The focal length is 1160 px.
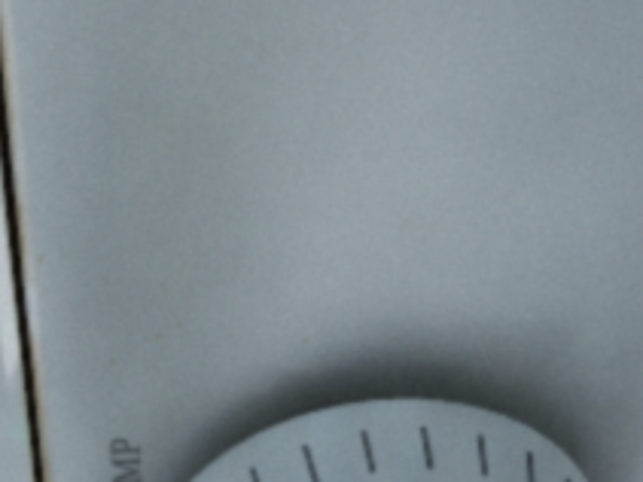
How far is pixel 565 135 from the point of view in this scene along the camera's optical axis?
128 mm

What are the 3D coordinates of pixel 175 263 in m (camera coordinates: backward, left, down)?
(-0.128, 0.016, 0.003)

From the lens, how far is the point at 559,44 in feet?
0.399

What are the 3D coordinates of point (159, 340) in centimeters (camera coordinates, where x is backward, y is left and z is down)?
(-13.4, 1.9, 1.1)

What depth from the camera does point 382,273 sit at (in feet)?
0.439

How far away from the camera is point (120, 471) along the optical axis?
0.144 meters

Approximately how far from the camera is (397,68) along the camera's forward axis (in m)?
0.120

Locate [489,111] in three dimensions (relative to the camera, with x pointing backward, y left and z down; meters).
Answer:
(-0.125, -0.017, -0.013)

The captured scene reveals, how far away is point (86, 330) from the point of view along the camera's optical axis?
0.431 feet

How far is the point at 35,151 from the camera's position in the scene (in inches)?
4.63

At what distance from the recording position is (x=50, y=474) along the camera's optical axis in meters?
0.143

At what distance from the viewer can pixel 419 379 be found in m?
0.144
